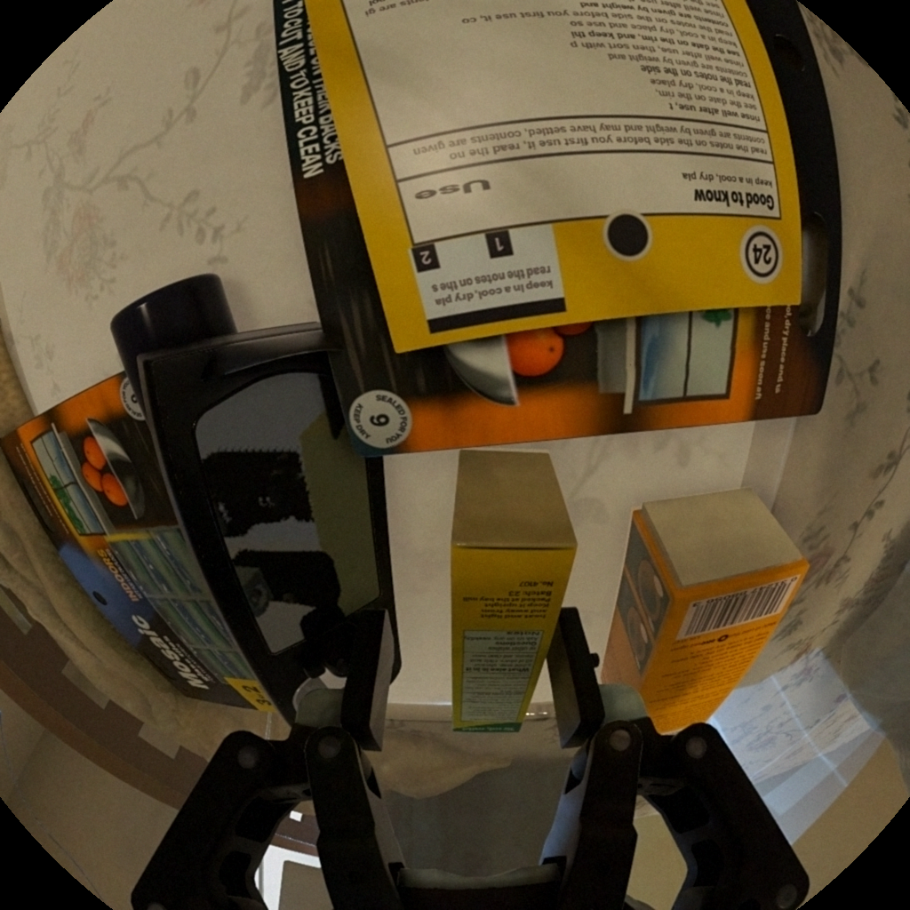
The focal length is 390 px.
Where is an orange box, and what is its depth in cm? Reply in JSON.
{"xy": [742, 580], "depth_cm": 8.3}
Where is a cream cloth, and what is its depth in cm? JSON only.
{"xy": [98, 619], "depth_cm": 14.3}
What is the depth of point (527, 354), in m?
0.078
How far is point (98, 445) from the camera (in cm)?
9.8
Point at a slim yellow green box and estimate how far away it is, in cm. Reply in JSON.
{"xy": [498, 585], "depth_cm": 8.2}
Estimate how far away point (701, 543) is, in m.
0.096
